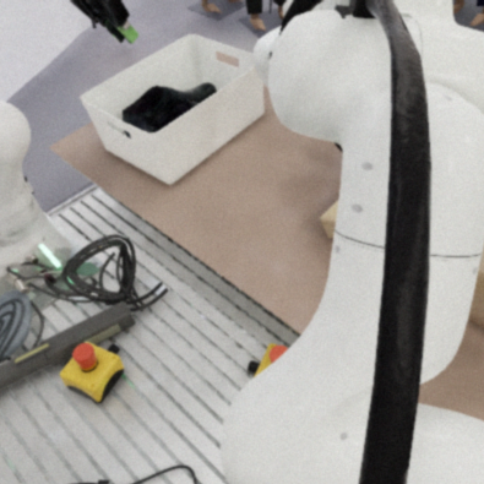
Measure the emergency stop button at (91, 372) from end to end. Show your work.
Physical size ~ 8.7 cm
Opposite edges: (78, 394), (105, 350)
Size in the image = sqrt((105 - 78)**2 + (394 - 350)**2) = 52 px
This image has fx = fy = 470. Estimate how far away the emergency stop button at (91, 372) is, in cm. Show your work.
Distance from the camera = focal length * physical size / size in the image = 470 * 8.7 / 52 = 78.6 cm
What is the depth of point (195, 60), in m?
1.19
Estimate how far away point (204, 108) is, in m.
0.96
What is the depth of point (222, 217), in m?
0.93
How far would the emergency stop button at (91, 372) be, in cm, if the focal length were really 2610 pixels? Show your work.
Distance from the camera = focal length * physical size / size in the image = 2610 * 8.7 / 52 = 436.7 cm
